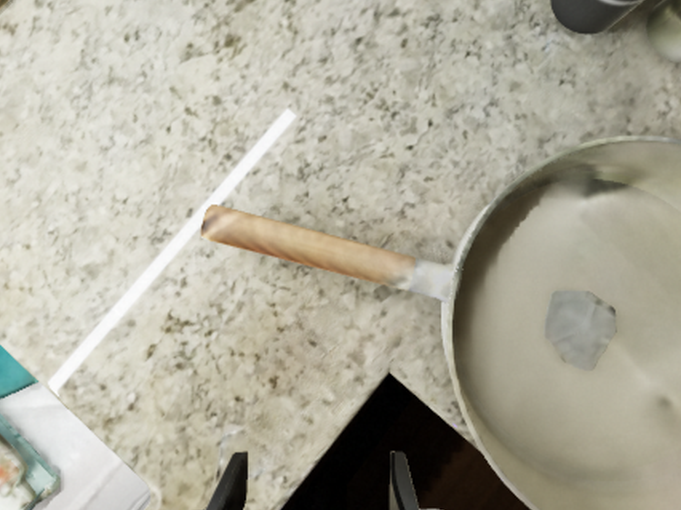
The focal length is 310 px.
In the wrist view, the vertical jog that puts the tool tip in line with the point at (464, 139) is 194 mm up.
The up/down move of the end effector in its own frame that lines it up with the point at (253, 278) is 67 mm up.
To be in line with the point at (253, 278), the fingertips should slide 69 mm left.
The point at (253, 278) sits 276 mm from the camera.
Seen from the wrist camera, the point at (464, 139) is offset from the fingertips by 122 mm right.
